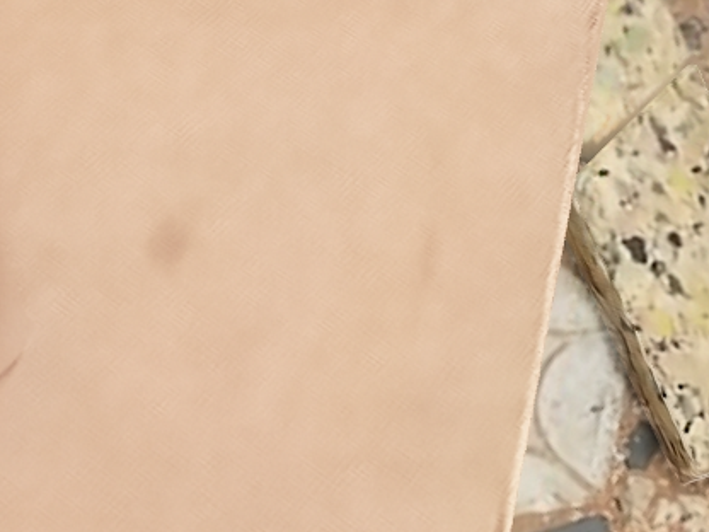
(1) What's the distance from my viewpoint to the speckled block @ column 704, row 399 (centimeters)? Roughly is fine.
Solution: 75 cm.
(2) How far away from the viewer does the spot at column 650, row 237 sit (centimeters)? Roughly is fine.
Solution: 78 cm.
(3) Is it more than 35 cm from the camera to the spot at column 679, row 179? (yes/no)
Solution: Yes.
